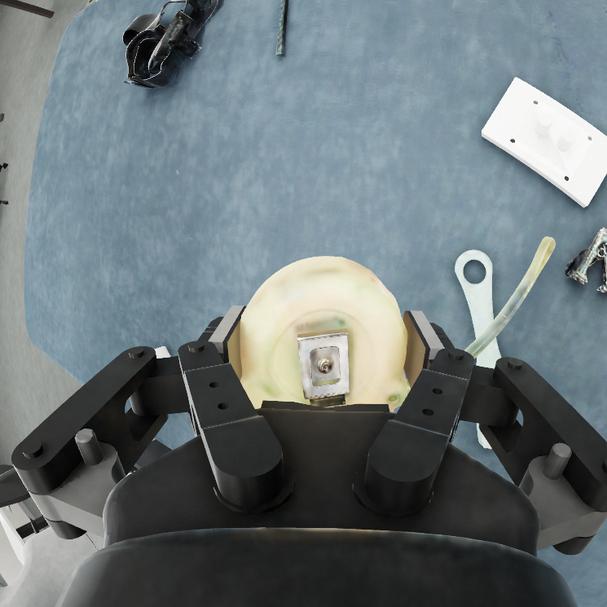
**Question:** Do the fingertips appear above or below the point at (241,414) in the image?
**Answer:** above

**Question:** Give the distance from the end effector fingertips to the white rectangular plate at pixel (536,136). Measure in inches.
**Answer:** approx 8.8 in

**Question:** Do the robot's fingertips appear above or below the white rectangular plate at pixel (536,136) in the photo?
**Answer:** below

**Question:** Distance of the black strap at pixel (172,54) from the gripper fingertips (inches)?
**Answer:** approx 15.9 in

